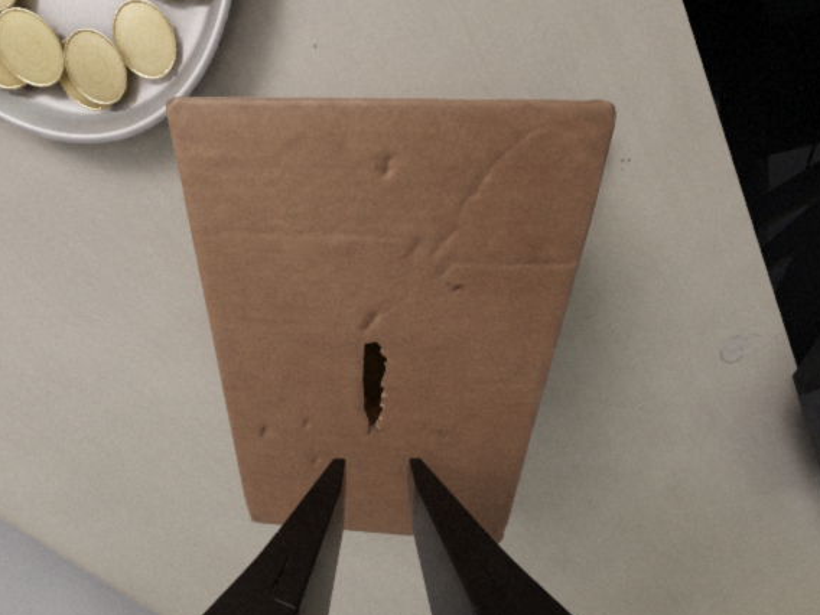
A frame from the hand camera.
vertical offset of the light grey plate @ (62,117) from the tool axis in the gripper's frame? Tell me briefly.
114 millimetres up.

how far left or right do the fingers have to go to be in line with the light grey plate @ (62,117)
Tell me briefly.
That's 177 millimetres left.

Tool frame: the gold coin @ (42,55)'s up/down offset from the tool axis? Tell me briefly.
142 millimetres up relative to the gripper axis.

Tell me which way, left or right, the TCP should go for the gold coin @ (42,55). Tell me briefly.
Left, judging by the image.

How far in front of the end effector tip, along its axis, is the brown cardboard box @ (420,305)? Tell me briefly.
33 millimetres ahead.

How far forward must the end effector still travel before its fingertips come level with the light grey plate @ (62,117)? Tell me briefly.
I'd say 144 millimetres.

In the wrist cam, what up/down offset separates the end effector's pointing axis from the brown cardboard box @ (420,305)? Tell me briefly.
Target offset 44 millimetres up.

